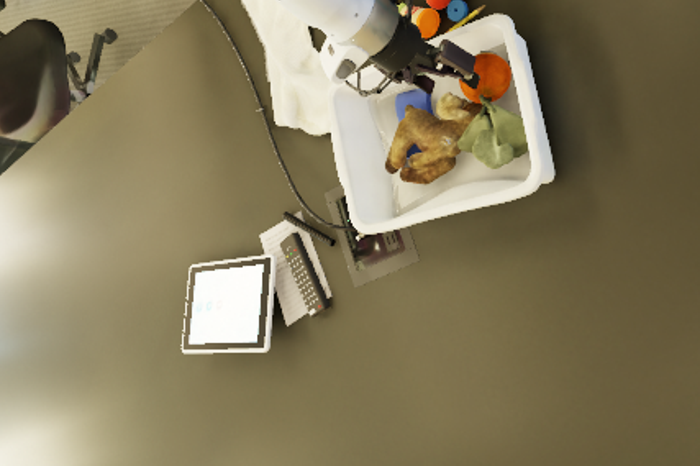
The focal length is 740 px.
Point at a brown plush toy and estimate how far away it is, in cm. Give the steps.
Pixel: (453, 118)
Edge pixels: (408, 182), (450, 93)
Size in the image = √((450 - 408)² + (182 - 93)²) = 98 px
Real size ≈ 16.9 cm
Depth = focal length × real size / size in the image = 740 × 16.9 / 98 = 127.6 cm
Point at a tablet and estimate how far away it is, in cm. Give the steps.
Pixel: (223, 297)
Edge pixels: (229, 259), (229, 352)
Size in the image = 352 - 259 = 93 px
Real size ≈ 19.2 cm
Depth = focal length × real size / size in the image = 740 × 19.2 / 93 = 152.8 cm
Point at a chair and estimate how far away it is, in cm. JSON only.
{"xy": [43, 73], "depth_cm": 260.2}
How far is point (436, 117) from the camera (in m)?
1.25
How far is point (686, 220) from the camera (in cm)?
101.7
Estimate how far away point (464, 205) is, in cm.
111.5
